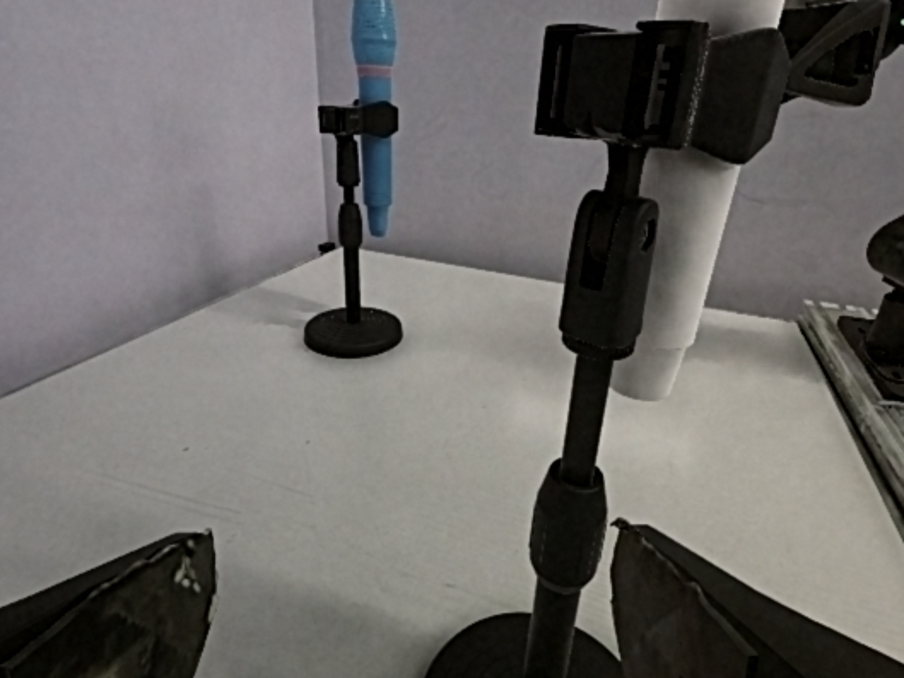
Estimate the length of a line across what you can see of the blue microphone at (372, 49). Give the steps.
Physical size ≈ 4.2 cm
Opposite edges: (352, 49), (396, 49)
Apparent size = 396 - 352 = 44 px
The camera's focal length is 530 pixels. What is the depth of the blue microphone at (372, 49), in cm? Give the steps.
Distance = focal length × physical size / apparent size = 530 × 4.2 / 44 = 50.6 cm
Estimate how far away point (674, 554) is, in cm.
6.4
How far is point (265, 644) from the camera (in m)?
0.274
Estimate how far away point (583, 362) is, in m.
0.159
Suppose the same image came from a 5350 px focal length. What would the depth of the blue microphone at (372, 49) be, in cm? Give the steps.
Distance = focal length × physical size / apparent size = 5350 × 4.2 / 44 = 510.7 cm
